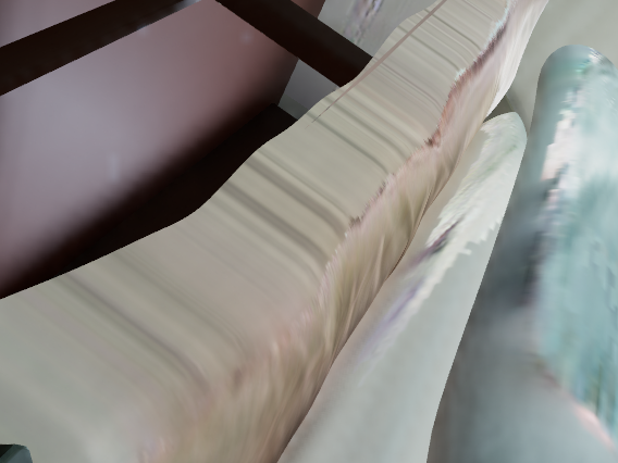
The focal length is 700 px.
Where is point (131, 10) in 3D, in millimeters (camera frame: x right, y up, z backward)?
(-151, 192, -607)

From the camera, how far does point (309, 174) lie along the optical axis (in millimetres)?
292

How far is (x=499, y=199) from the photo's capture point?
396 mm

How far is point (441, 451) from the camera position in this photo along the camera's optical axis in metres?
0.132

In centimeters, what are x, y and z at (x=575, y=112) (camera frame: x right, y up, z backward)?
(10.2, 4.5, -25.5)

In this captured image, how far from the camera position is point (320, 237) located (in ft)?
0.891

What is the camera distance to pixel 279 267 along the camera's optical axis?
25.3 centimetres

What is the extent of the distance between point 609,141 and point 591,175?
4.1 cm

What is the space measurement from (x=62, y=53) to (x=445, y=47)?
296 millimetres

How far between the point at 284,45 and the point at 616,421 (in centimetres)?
61.0

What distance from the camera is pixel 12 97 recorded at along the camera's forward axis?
801 millimetres

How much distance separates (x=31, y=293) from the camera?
0.195 metres

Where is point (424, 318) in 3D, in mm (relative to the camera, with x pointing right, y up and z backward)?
(51, -37, -305)

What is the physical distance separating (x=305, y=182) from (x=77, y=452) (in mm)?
144

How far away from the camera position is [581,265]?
0.164m

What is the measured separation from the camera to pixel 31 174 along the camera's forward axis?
954 millimetres

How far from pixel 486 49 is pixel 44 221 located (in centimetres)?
80.5

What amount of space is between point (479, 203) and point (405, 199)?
3.00 inches
